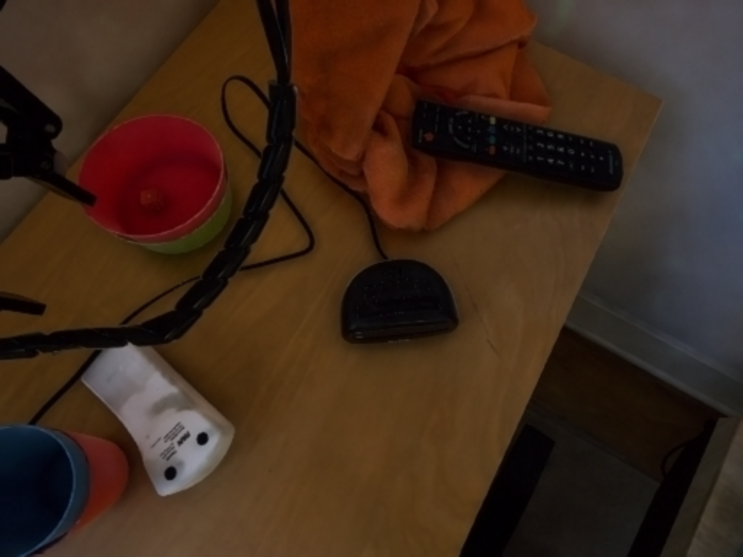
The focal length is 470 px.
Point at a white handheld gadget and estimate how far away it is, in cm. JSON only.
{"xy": [179, 438], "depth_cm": 34.8}
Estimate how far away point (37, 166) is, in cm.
24.3
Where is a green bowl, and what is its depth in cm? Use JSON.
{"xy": [190, 241], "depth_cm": 40.9}
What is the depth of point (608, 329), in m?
1.131
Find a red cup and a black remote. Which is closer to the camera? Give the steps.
Red cup: at (112, 480), depth ~ 33.4 cm
Black remote: at (459, 141), depth ~ 42.3 cm
Depths: 33.4 < 42.3
Closer to the camera: red cup
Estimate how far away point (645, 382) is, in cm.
117.7
